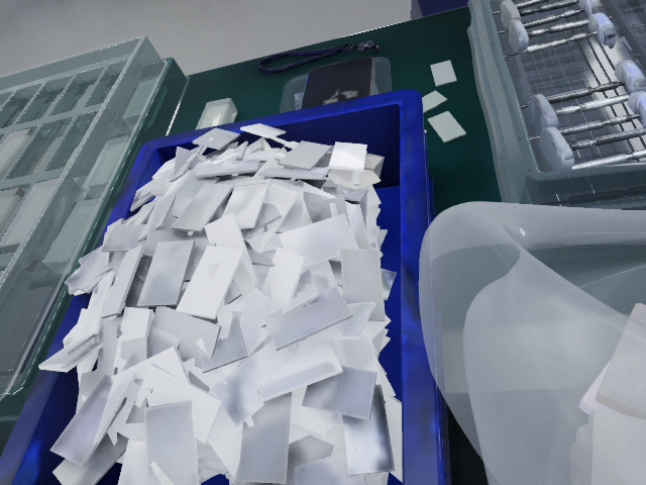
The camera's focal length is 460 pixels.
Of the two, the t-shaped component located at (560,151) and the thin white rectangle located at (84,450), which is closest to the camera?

the thin white rectangle

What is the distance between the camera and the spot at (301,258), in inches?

8.6 inches

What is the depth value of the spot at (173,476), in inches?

7.7 inches

